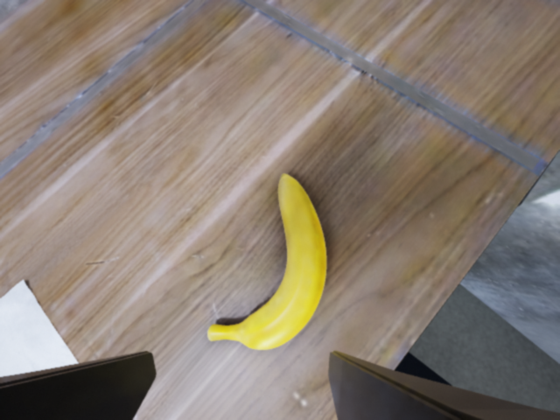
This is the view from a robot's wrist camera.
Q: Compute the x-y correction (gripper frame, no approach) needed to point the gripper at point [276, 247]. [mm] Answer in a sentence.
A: It's 10 millimetres to the right and 20 millimetres down in the gripper's frame.
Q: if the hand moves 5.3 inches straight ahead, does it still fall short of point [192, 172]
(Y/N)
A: Y
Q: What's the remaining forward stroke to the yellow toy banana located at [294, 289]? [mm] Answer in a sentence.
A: The forward offset of the yellow toy banana located at [294, 289] from the gripper's fingertips along the gripper's axis is 91 millimetres.
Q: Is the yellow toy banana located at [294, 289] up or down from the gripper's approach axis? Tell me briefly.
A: It's down.
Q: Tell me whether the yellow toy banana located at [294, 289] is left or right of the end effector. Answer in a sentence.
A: From the hand's current position, the yellow toy banana located at [294, 289] is to the right.
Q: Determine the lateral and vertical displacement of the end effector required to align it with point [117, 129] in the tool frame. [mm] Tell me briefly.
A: You'd move 194 millimetres to the left and 101 millimetres up.
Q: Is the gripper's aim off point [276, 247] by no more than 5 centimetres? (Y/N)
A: Y
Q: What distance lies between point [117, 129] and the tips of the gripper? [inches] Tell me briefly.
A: The distance separating point [117, 129] from the fingertips is 12.6 inches.
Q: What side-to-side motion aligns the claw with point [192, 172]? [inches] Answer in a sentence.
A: The side-to-side move that centers the gripper on point [192, 172] is 3.4 inches to the left.
